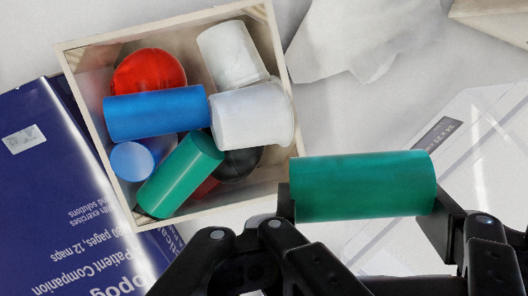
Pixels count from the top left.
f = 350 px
> Determine whether the green cylinder block at (376, 191) is narrower than 6.1 cm. (Y/N)
Y
> Determine whether the blue cylinder block at (119, 111) is narrower than 1 cm. (Y/N)
N
> How far does the crumpled white sheet at (374, 11) sit from the white cylinder at (250, 117) in cm? Leave out the unit.
11.8
> How far away from the viewer does the crumpled white sheet sit in cm? Leave out the unit.
25.0
